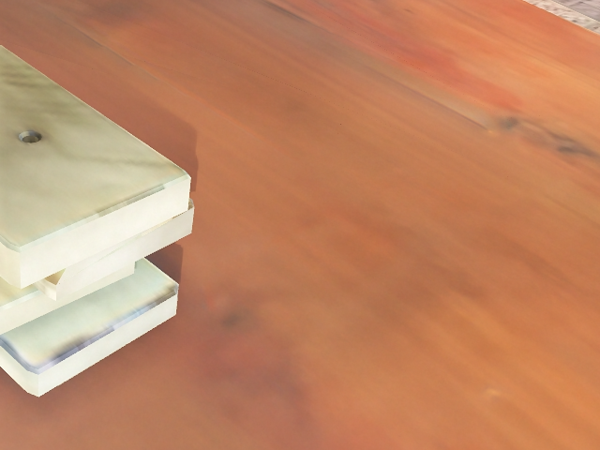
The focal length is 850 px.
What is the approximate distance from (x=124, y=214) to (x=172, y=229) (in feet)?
0.071

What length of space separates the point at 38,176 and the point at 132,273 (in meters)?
0.037

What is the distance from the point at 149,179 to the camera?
208 millimetres

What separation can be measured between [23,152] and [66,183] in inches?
0.64

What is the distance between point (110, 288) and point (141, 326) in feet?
0.043

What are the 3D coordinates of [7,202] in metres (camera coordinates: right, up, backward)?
(-0.066, 0.005, -0.193)

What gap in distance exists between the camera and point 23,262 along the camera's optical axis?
0.183 metres

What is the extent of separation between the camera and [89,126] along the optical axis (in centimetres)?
22.3

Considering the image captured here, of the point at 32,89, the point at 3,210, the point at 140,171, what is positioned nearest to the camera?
the point at 3,210

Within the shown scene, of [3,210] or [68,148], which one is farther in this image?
[68,148]

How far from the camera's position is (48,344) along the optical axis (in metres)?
0.204

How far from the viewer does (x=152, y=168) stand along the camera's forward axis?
8.37 inches

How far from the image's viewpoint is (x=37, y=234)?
0.608 feet

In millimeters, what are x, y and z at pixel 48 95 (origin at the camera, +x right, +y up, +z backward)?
(-68, 35, -232)

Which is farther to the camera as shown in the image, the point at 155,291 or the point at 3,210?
the point at 155,291

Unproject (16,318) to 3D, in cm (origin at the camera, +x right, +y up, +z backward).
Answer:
(-6.7, -2.2, -20.1)

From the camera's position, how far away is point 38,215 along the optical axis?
0.191m

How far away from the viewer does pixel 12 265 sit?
0.184 m

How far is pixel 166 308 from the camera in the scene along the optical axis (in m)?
0.226

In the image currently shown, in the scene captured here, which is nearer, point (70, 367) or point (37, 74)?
point (70, 367)

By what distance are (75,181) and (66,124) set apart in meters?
0.026

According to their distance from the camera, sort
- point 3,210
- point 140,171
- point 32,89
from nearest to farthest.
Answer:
point 3,210 → point 140,171 → point 32,89

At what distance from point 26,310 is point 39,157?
0.123 feet
